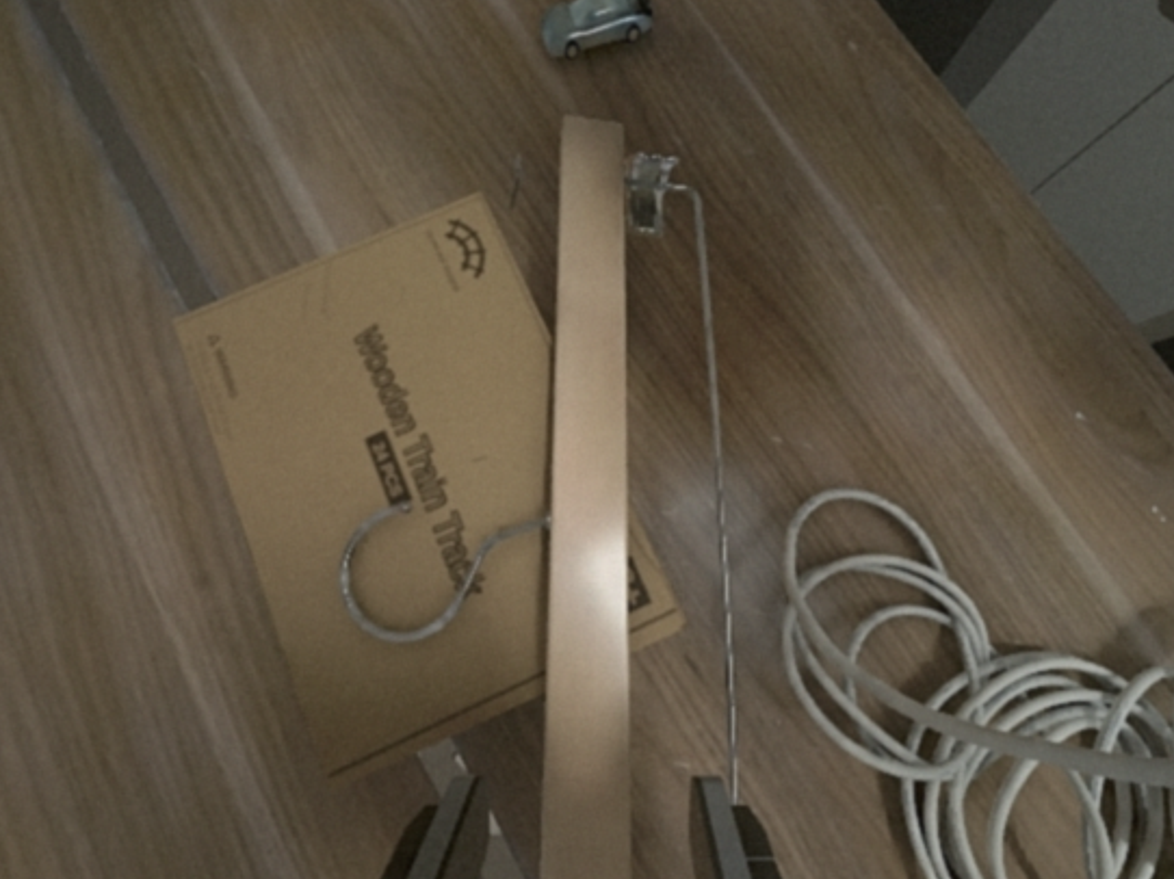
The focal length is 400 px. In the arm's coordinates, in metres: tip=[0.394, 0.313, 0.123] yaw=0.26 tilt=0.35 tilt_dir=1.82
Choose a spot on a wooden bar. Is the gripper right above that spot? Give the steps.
Wooden bar: at (592, 317)
Going straight down, the gripper lands at: (595, 743)
Gap right in the image ≈ -0.002 m
Gap up in the image ≈ 0.151 m
Image right, in the arm's axes = (cos(yaw), sin(yaw)) = (cos(0.26), sin(0.26)) = (0.966, 0.257)
Image up, in the arm's axes = (-sin(yaw), cos(yaw)) = (-0.257, 0.966)
Move = gap right · image right + gap up · image up = -0.002 · (0.966, 0.257) + 0.151 · (-0.257, 0.966) = (-0.041, 0.145) m
New position = tip + move = (0.394, 0.313) + (-0.041, 0.145) = (0.353, 0.458) m
Length of the move = √((-0.041)² + 0.145²) = 0.151 m
Lined up (within 0.02 m)? 0.151 ≥ 0.02, so no
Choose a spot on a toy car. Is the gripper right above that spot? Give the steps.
Toy car: at (603, 16)
Going straight down, the gripper lands at: (595, 743)
Gap right in the image ≈ 0.000 m
Gap up in the image ≈ 0.383 m
Image right, in the arm's axes = (cos(yaw), sin(yaw)) = (cos(0.26), sin(0.26)) = (0.966, 0.257)
Image up, in the arm's axes = (-sin(yaw), cos(yaw)) = (-0.257, 0.966)
Move = gap right · image right + gap up · image up = 0.000 · (0.966, 0.257) + 0.383 · (-0.257, 0.966) = (-0.098, 0.370) m
New position = tip + move = (0.394, 0.313) + (-0.098, 0.370) = (0.296, 0.683) m
Length of the move = √((-0.098)² + 0.370²) = 0.383 m
Lined up (within 0.02 m)? 0.383 ≥ 0.02, so no
